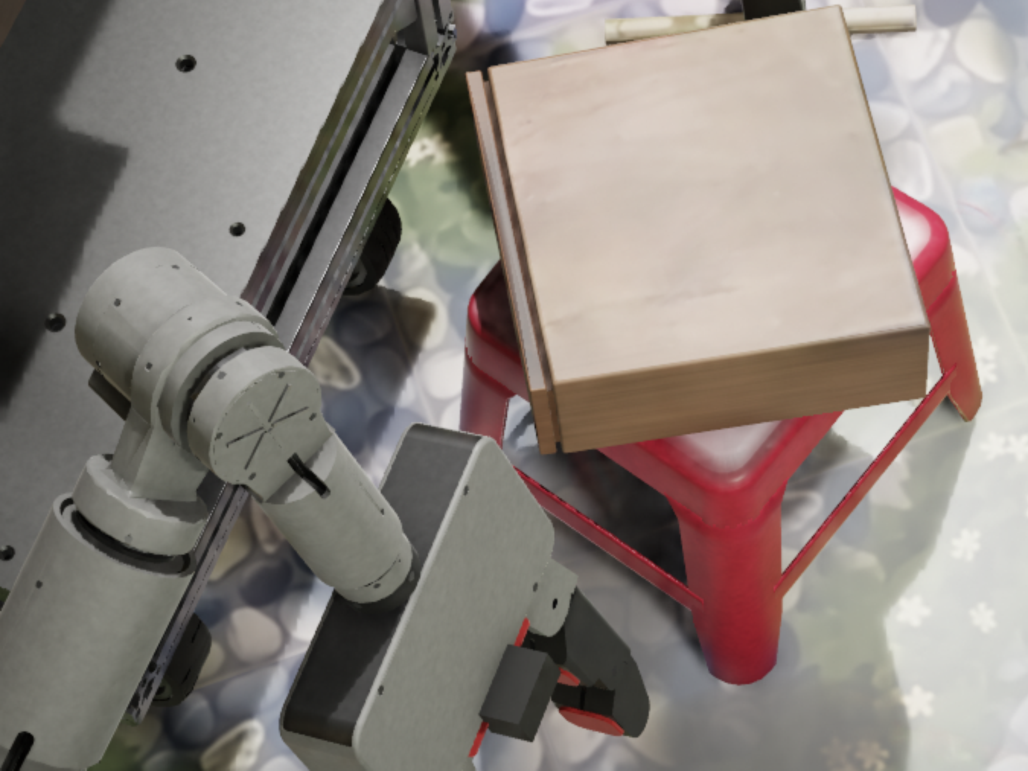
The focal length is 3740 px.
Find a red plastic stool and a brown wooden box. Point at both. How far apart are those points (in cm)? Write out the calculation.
Red plastic stool: at (747, 467), depth ~ 231.0 cm
Brown wooden box: at (711, 185), depth ~ 228.8 cm
Gap in the image plane ~ 17.5 cm
Depth gap = 231.0 - 228.8 = 2.2 cm
Total distance = sqrt(gap in the image plane**2 + depth gap**2) = sqrt(17.5**2 + 2.2**2) = 17.6 cm
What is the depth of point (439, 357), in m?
2.648
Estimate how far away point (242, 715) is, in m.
2.531
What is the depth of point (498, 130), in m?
2.330
